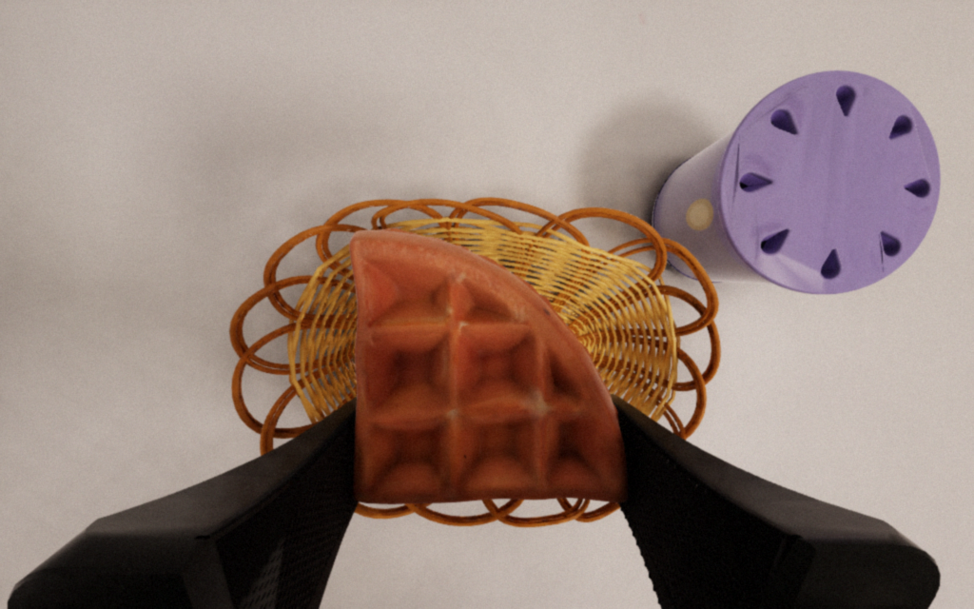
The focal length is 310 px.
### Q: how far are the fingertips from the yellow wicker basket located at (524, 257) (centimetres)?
about 6.6 cm

